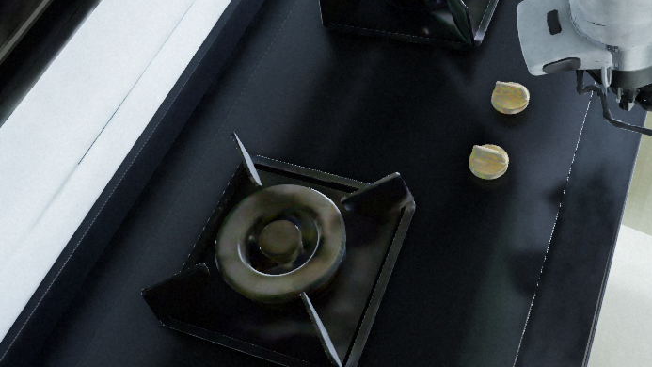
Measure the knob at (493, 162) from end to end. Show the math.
Physical span ~ 4.1 cm
Opposite edges: (469, 162), (507, 162)
Span in the image = 507 - 469 = 38 px
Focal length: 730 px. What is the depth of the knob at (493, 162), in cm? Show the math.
Distance from the camera = focal length * physical span / span in the image = 730 * 4.1 / 38 = 78.8 cm
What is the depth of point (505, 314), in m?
0.71
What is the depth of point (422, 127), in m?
0.85
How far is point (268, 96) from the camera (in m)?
0.92
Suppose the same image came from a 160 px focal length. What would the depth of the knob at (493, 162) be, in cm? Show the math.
Distance from the camera = focal length * physical span / span in the image = 160 * 4.1 / 38 = 17.3 cm
